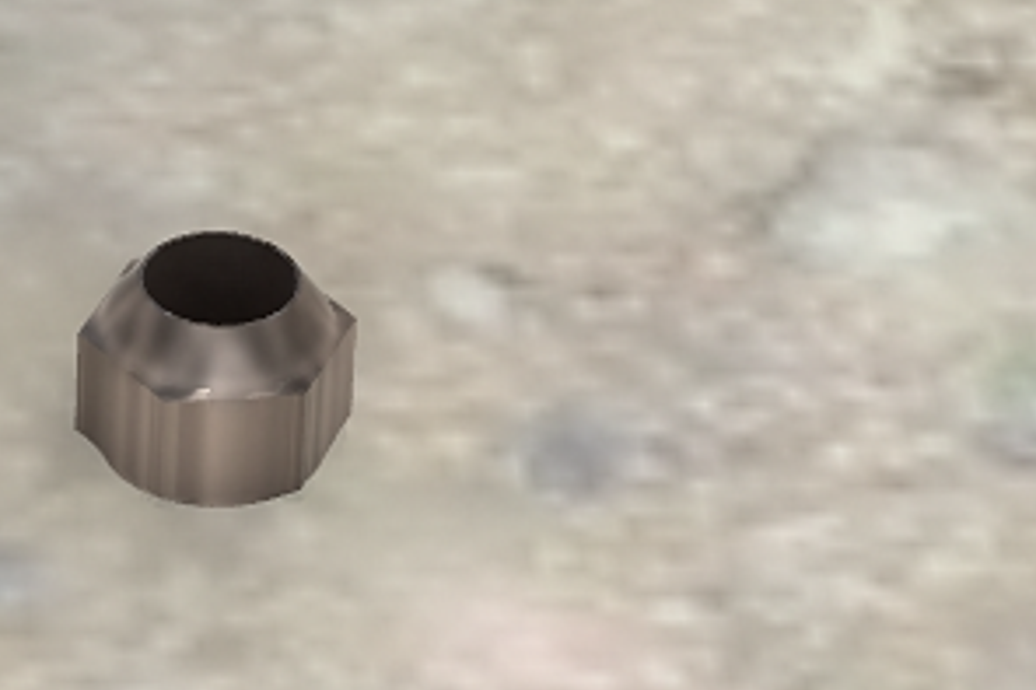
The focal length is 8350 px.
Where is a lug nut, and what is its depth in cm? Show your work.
Location: (253, 422)
Edge pixels: (136, 486), (297, 262)
Apparent size = √((297 − 136)² + (486 − 262)²) = 276 px
Physical size ≈ 2.2 cm
Distance from the camera = focal length × physical size / apparent size = 8350 × 2.2 / 276 = 66.6 cm
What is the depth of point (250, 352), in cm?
65.0
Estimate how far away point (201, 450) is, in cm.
65.2
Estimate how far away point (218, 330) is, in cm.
65.0
